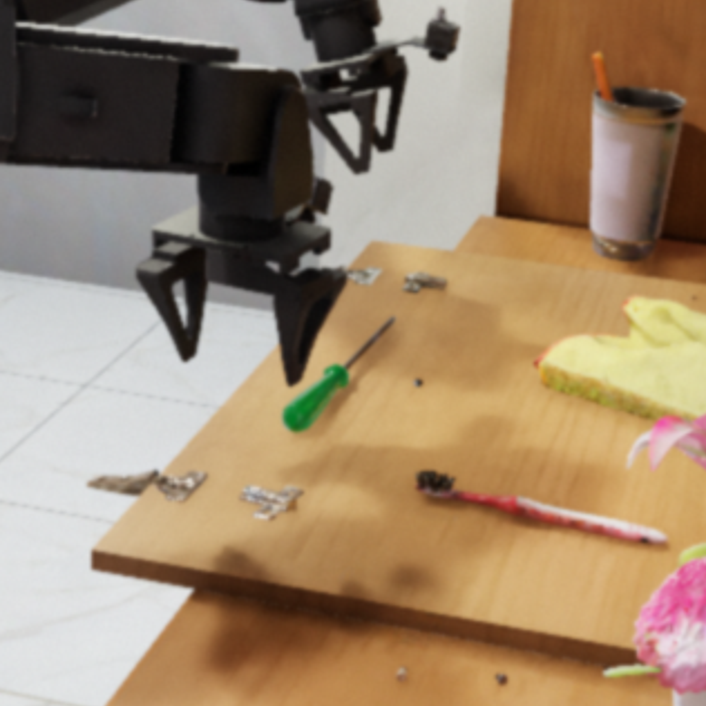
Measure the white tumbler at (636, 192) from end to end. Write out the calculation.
True size ≈ 18.5 cm
Edge pixels: (635, 261), (639, 87)
Size in pixels = √((639 − 635)² + (261 − 87)²) = 174 px
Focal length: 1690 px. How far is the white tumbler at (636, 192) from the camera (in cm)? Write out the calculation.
Distance from the camera = focal length × true size ÷ size in pixels = 1690 × 18.5 ÷ 174 = 179.7 cm
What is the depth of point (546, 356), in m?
1.371
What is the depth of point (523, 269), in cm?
163.3
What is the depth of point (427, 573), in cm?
108.5
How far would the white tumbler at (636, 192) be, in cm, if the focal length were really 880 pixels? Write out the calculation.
Distance from the camera = focal length × true size ÷ size in pixels = 880 × 18.5 ÷ 174 = 93.6 cm
